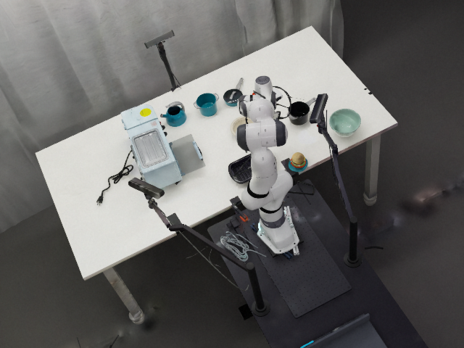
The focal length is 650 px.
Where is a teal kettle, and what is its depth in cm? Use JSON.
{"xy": [180, 116], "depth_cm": 366.6}
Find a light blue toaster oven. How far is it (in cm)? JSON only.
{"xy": [170, 172], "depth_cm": 336.4}
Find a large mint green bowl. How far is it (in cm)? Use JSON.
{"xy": [343, 124], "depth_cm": 353.0}
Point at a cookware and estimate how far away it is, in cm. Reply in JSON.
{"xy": [228, 97], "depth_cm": 371.6}
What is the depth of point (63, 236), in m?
4.31
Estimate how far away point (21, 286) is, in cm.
414.1
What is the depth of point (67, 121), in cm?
397.5
